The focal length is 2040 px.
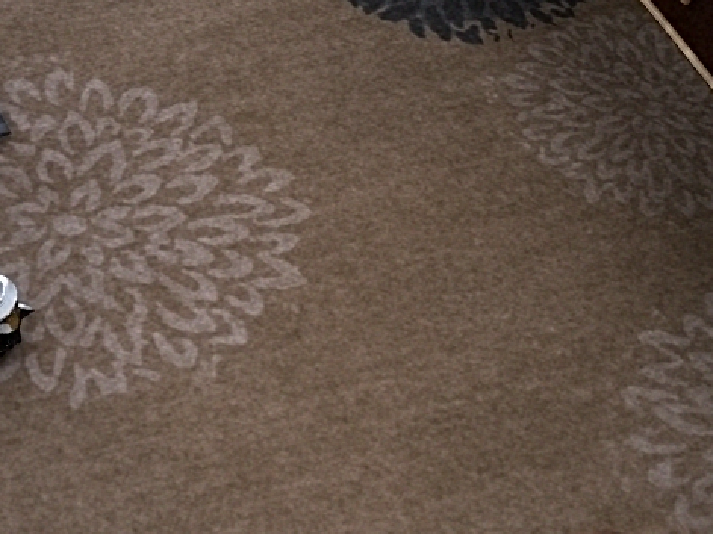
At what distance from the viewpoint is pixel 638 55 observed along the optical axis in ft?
6.987

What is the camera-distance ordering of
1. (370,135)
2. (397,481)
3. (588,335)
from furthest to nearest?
(370,135) > (588,335) > (397,481)

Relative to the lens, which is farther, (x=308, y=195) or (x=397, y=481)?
(x=308, y=195)

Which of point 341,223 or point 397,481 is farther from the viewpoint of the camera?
point 341,223

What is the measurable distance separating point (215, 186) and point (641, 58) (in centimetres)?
49.7

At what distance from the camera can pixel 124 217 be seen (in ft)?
6.154

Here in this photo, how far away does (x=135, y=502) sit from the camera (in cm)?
165.0

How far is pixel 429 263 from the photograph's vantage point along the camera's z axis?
188.1 centimetres

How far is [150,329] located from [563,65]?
57.0 centimetres

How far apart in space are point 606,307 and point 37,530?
22.48 inches

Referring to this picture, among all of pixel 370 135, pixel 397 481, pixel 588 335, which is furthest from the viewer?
pixel 370 135

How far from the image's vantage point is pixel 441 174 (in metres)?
1.967

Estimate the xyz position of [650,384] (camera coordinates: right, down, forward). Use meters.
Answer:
(0.260, 0.105, 1.809)

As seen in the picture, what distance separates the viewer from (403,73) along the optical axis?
2065 millimetres

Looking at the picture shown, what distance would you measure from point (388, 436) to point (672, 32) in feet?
1.363

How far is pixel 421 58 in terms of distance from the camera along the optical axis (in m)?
2.085

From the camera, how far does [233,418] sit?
1725 millimetres

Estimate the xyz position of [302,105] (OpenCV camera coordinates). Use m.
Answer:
(-0.054, -0.160, 2.013)

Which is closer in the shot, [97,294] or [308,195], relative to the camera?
[97,294]

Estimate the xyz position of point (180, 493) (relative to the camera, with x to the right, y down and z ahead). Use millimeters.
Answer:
(-144, 186, 1662)

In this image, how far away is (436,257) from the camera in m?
1.887

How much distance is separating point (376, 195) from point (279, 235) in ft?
0.363

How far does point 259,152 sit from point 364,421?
0.341 metres
